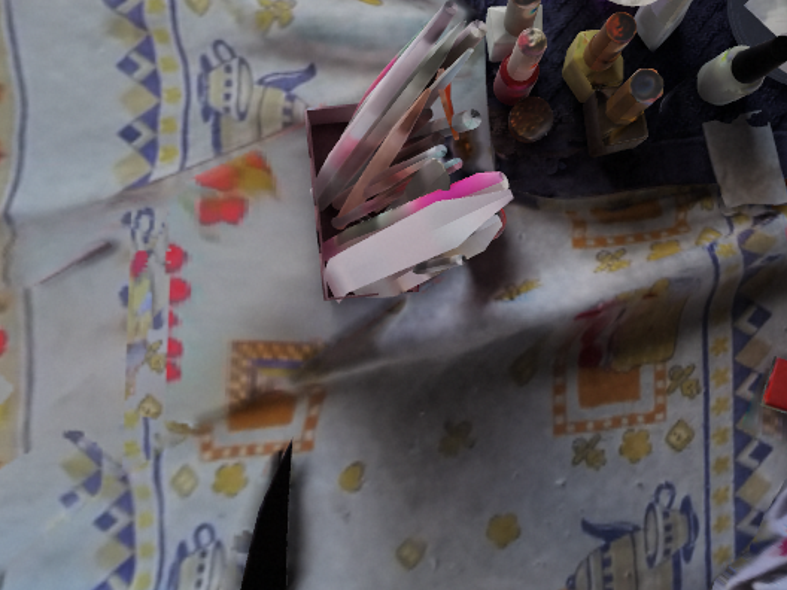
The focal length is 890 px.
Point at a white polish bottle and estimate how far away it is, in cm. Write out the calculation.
Location: (728, 90)
Edges: (717, 56), (737, 98)
Size in pixels = √((737 − 717)² + (98 − 56)²) = 47 px
Actual size ≈ 2.6 cm
Distance from the camera = focal length × actual size ÷ size in pixels = 890 × 2.6 ÷ 47 = 49.2 cm
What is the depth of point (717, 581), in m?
0.532
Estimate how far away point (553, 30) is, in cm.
52.6
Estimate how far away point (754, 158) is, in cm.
52.4
